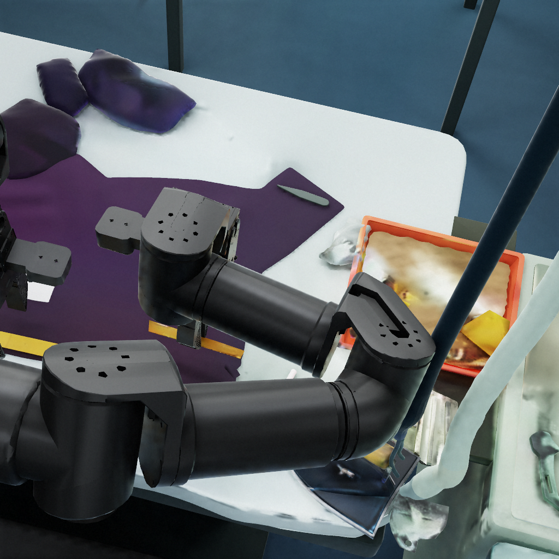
Q: I want to know how far the white hose @ [487, 391] is from the camera.
A) 2599 millimetres
B) 1476 millimetres
C) 476 millimetres
D) 838 millimetres
A: D) 838 millimetres
Q: which is deeper point [323, 191] or point [266, 460]
A) point [323, 191]
B) point [266, 460]
A: A) point [323, 191]
Q: What's the distance to point [241, 223] from the camera position?
A) 2810 millimetres
B) 10858 millimetres
C) 5524 millimetres
D) 1430 millimetres
A: D) 1430 millimetres
Q: Estimate depth: point [297, 533].
A) 769 millimetres
B) 1241 millimetres
C) 477 millimetres
A: B) 1241 millimetres
Q: Seen from the camera, which is farther off, point [190, 250] or point [57, 351]?
A) point [57, 351]
B) point [190, 250]
A: B) point [190, 250]
Q: What's the as-the-crow-flies distance from point [241, 223] to the white hose @ [487, 391]?
A) 1391 millimetres
B) 678 millimetres
A: B) 678 millimetres
Q: Estimate depth: point [412, 407].
A) 4089 millimetres
B) 1572 millimetres
C) 2535 millimetres
D) 975 millimetres
A: D) 975 millimetres
Q: In three-dimensional space, how far apart are point [266, 460] and point [412, 407]?
A) 123 millimetres
B) 263 millimetres
A: B) 263 millimetres
